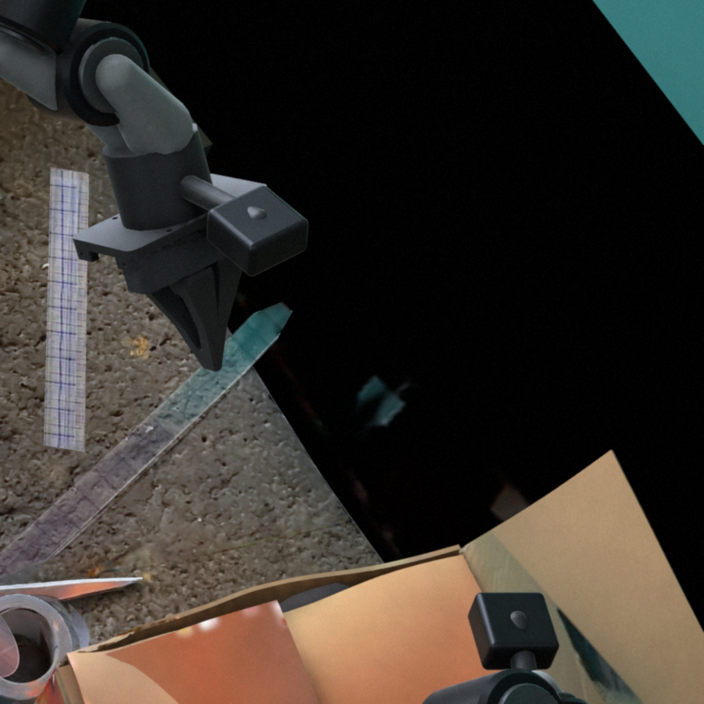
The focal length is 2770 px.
Input: Farther one, the long translucent strip at <192, 397> or the point at <509, 9>?
Output: point at <509, 9>
Input: distance camera the point at <465, 13>
Answer in feet.
Output: 8.0
Input: How far into the scene is the blue lined strip at <67, 305>, counting from the camera? Answer in feet.
Output: 6.4
